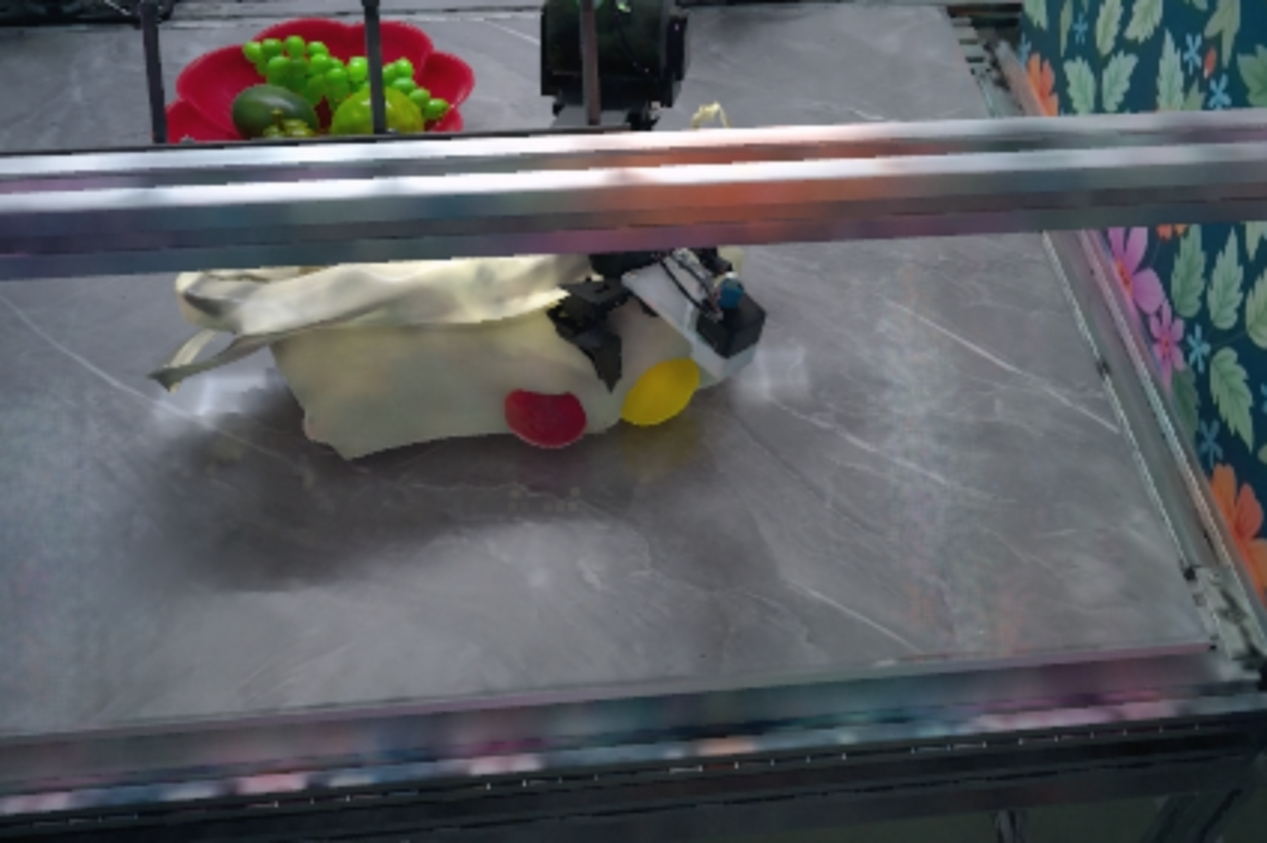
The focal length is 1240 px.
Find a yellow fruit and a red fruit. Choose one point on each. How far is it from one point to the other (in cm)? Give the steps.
Yellow fruit: pixel (676, 378), depth ≈ 82.0 cm
Red fruit: pixel (554, 417), depth ≈ 80.3 cm
Offset in the image plane ≈ 8.2 cm
Depth offset = 82.0 − 80.3 = 1.7 cm
Total distance = √(offset in the image plane² + depth offset²) = √(8.2² + 1.7²) = 8.4 cm
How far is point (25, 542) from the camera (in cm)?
77.7
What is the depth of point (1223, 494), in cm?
87.9
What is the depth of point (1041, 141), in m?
0.441
